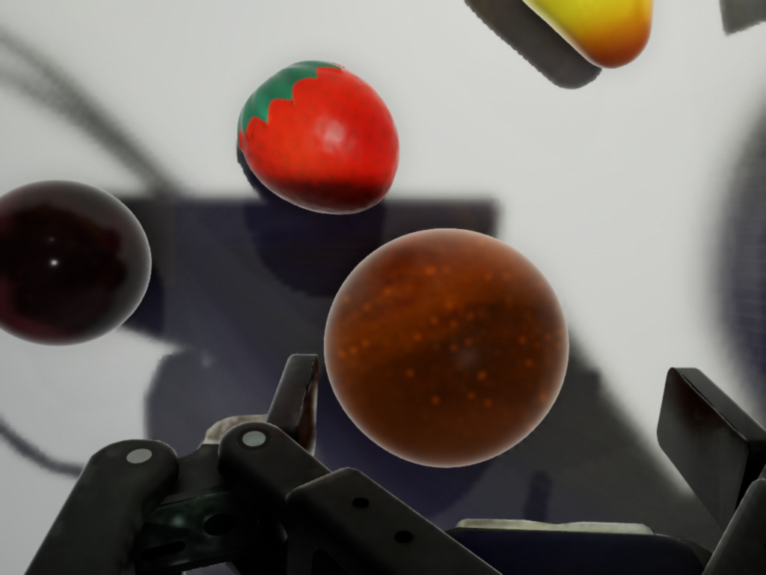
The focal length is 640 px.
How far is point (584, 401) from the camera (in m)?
0.236
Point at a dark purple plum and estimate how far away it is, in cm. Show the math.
Location: (57, 269)
Opposite edges: (75, 181), (75, 345)
Span in the image = 345 - 181 = 164 px
True span ≈ 4.9 cm
Distance = focal length × true span / span in the image = 640 × 4.9 / 164 = 19.1 cm
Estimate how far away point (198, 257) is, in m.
0.222
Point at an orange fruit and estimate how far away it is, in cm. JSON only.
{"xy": [479, 366], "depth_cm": 15.7}
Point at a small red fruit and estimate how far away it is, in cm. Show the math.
Location: (323, 111)
Opposite edges: (252, 92), (391, 185)
Span in the image = √((391 - 252)² + (185 - 92)²) = 167 px
True span ≈ 4.5 cm
Distance = focal length × true span / span in the image = 640 × 4.5 / 167 = 17.2 cm
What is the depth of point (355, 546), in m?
0.082
